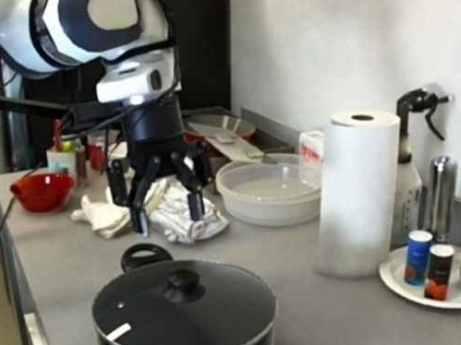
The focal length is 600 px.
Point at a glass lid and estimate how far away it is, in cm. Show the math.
Position in the image: (192, 305)
Edges: (91, 310), (277, 310)
Size in the image = 277 − 91 = 186 px
Real size ≈ 24.3 cm
Distance = focal length × real size / size in the image = 600 × 24.3 / 186 = 78.4 cm
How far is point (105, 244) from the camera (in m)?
1.209
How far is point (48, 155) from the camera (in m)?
1.509
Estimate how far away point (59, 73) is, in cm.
171.9
